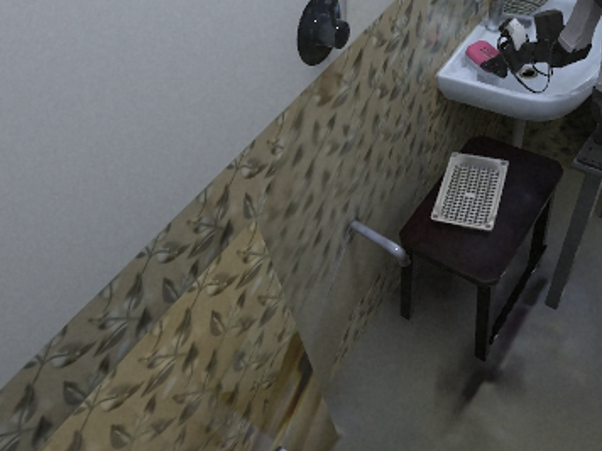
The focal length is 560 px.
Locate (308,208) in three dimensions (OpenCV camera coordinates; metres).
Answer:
(0.018, -0.040, 1.326)

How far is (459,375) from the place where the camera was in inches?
73.81

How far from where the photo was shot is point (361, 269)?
1.751 m

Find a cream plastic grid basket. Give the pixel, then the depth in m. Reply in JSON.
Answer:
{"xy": [462, 184], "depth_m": 1.711}

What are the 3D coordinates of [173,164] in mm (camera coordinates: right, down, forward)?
(-206, -99, 908)

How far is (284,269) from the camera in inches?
53.30

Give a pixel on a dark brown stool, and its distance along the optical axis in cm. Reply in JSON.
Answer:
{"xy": [540, 184], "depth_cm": 166.9}

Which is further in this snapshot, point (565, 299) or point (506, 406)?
point (565, 299)

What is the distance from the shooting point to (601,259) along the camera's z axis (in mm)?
2040

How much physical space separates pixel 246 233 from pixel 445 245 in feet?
2.726

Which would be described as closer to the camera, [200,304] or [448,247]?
[200,304]

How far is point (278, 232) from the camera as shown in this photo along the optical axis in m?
1.258

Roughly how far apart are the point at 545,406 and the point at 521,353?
17.9 cm

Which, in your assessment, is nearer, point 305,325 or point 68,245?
point 68,245

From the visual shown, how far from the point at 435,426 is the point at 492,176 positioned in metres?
0.806

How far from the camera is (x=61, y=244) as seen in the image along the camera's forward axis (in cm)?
79.7

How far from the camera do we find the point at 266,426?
1.328 m

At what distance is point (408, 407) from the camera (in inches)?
72.48

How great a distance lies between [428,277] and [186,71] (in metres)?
1.491
